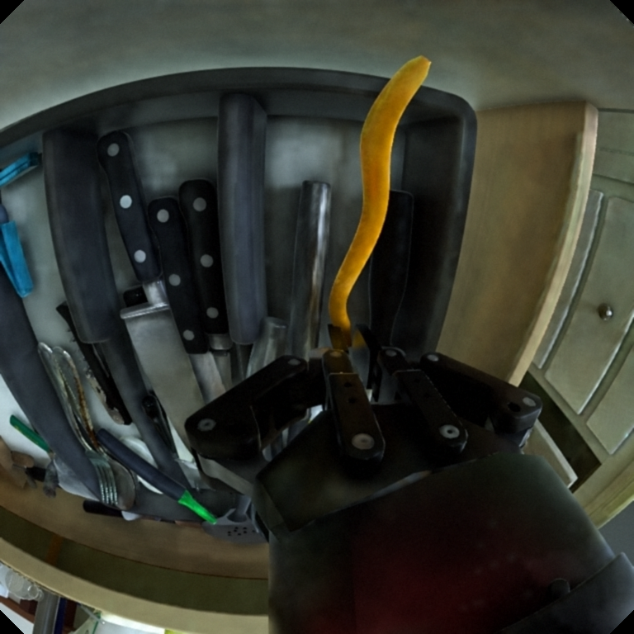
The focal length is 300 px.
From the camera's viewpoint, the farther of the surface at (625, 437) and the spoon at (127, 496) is the surface at (625, 437).
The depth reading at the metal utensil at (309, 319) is 18 cm.
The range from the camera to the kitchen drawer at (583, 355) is 46 cm.
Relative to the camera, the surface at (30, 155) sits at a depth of 11 cm.
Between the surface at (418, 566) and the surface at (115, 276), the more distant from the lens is the surface at (115, 276).
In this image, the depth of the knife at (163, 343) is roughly 19 cm.
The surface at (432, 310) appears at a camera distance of 16 cm.
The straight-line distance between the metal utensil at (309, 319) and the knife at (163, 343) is 10 cm.
